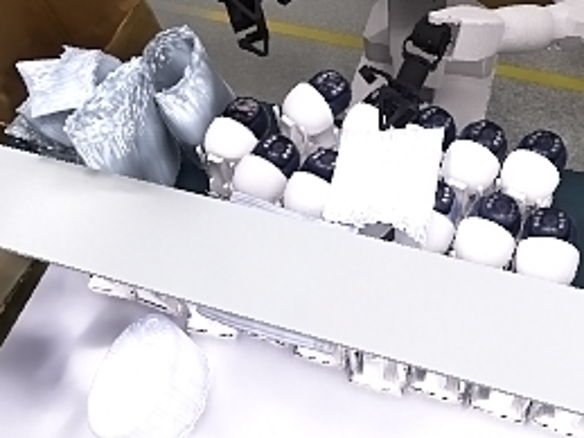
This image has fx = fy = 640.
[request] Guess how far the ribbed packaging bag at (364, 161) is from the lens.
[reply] Approximately 4.1ft
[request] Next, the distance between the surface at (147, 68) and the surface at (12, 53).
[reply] Approximately 3.5ft
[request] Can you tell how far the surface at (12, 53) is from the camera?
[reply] Approximately 7.3ft
